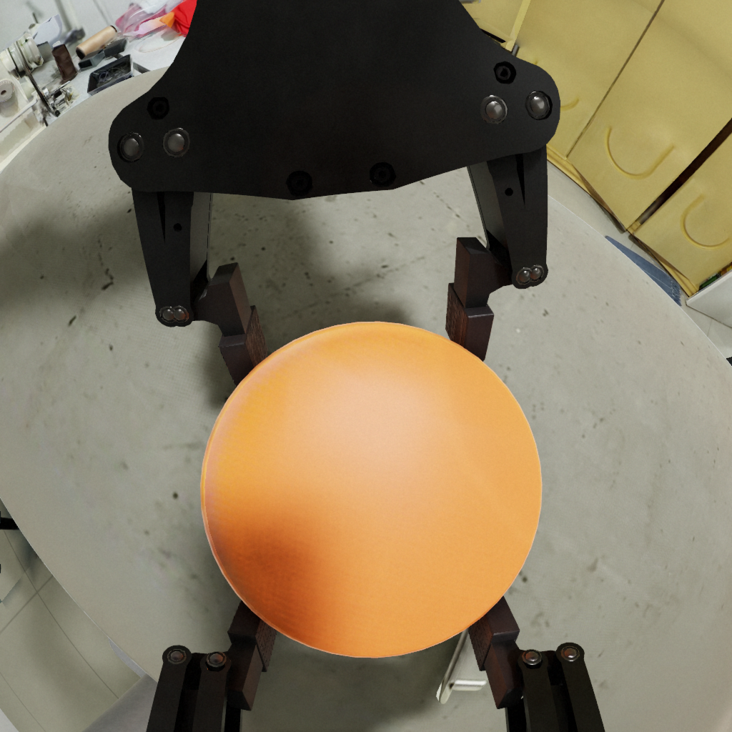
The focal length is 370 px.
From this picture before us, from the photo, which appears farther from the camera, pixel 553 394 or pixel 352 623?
pixel 553 394

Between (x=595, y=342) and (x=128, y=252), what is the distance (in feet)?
0.858

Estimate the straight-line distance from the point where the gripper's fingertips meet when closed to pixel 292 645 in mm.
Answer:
64

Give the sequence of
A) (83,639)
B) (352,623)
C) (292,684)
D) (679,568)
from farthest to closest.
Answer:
(83,639) → (679,568) → (292,684) → (352,623)

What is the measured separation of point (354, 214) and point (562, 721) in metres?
0.215

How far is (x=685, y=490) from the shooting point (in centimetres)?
15.2

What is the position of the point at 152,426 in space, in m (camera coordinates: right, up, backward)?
(-0.095, -0.027, -0.144)

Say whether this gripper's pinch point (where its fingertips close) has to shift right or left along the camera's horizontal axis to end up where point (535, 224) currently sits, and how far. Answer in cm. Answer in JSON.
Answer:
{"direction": "right", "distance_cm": 3.7}

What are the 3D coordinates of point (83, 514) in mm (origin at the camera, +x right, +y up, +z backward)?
(-132, -69, -127)

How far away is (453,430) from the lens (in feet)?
0.296

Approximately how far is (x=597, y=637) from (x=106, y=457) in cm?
25.6

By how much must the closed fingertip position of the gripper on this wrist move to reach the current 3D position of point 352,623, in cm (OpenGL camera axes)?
(-0.5, 1.0, 1.2)

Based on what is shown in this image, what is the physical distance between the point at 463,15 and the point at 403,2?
0.43 inches

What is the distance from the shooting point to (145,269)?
167mm

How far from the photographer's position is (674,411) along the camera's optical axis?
6.55 inches

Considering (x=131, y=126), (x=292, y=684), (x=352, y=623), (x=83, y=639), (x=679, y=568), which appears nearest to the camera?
(x=131, y=126)

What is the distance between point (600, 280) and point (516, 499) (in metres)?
0.168

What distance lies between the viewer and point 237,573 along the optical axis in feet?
0.250

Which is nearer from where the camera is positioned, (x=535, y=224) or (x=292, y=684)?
(x=535, y=224)

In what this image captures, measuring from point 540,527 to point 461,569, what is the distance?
8.6 centimetres

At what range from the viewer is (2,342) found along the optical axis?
5.79 inches

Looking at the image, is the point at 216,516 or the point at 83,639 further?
the point at 83,639

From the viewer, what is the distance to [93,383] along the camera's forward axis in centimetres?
14.7

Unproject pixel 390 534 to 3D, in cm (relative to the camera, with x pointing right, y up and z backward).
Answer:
(0.6, -4.0, -8.2)

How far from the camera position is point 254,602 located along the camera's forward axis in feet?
0.244

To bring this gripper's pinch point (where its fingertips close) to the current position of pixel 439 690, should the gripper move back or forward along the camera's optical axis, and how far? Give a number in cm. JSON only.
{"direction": "forward", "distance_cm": 2.9}

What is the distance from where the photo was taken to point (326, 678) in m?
0.117
